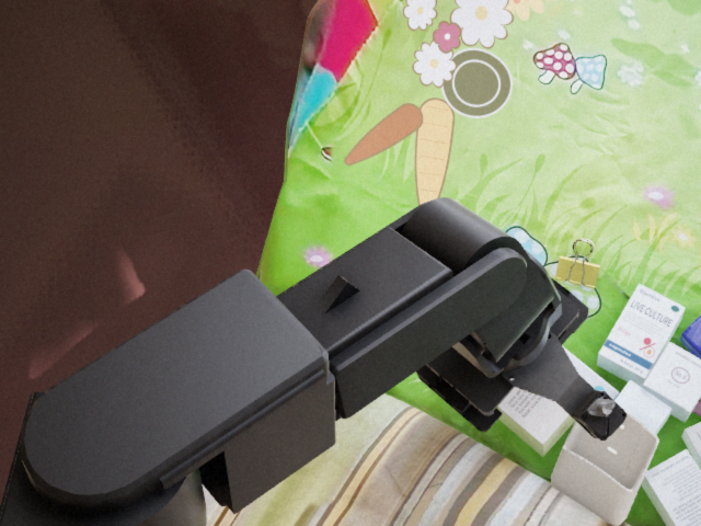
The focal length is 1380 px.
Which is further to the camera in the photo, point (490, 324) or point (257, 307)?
point (490, 324)

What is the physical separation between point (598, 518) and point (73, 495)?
477 millimetres

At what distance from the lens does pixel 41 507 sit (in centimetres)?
71.4

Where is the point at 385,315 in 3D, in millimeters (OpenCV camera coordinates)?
(20, 30, 798)

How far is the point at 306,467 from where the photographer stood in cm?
104.5

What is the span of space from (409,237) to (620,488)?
29.5 centimetres

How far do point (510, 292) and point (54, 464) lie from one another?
300 millimetres

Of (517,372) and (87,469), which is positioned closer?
(87,469)

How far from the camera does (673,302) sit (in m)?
1.073

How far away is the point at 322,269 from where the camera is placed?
83.5cm

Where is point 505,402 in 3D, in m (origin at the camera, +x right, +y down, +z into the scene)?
(0.119, 0.107, 1.052)

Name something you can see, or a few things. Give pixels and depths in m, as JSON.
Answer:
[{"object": "yellow binder clip", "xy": [567, 267], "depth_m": 1.122}, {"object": "light grey holder", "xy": [613, 486], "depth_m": 1.026}]

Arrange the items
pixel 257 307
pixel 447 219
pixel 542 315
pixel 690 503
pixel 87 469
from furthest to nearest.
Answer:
pixel 690 503 → pixel 542 315 → pixel 447 219 → pixel 257 307 → pixel 87 469

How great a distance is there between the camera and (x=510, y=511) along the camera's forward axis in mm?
1018

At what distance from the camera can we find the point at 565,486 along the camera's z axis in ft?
3.460

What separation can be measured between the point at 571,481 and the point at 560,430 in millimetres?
40

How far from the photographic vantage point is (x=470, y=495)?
3.337 ft

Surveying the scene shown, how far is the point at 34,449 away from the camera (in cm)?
71.2
